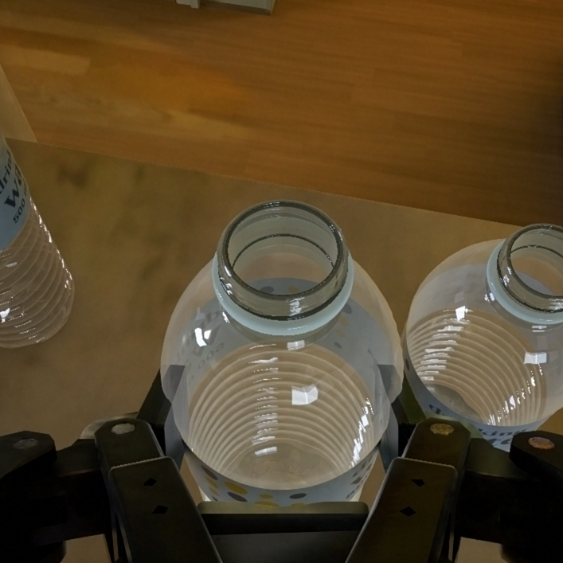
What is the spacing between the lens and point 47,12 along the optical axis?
1.771 meters

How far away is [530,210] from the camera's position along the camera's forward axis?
4.924ft

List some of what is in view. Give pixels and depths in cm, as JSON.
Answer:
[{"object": "clear water bottle", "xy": [295, 360], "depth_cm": 14.3}]

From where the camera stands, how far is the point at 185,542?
0.336 ft

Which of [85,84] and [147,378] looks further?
[85,84]

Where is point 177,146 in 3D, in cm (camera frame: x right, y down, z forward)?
(-23.6, -30.4, 157.3)

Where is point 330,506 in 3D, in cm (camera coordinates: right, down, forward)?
(0.9, 3.9, 12.1)

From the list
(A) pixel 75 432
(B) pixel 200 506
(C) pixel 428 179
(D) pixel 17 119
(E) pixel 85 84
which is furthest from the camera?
(E) pixel 85 84

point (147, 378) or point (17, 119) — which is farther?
point (17, 119)

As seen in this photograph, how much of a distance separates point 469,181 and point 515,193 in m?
0.102

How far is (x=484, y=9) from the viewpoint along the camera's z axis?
1.791 metres

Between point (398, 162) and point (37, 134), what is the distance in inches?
32.35

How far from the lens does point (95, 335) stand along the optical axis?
386mm

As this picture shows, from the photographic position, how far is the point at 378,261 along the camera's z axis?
1.348ft

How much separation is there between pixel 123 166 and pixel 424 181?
3.868 feet

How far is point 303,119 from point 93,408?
1331mm

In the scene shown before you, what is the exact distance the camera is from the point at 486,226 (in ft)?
1.390

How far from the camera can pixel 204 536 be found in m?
0.104
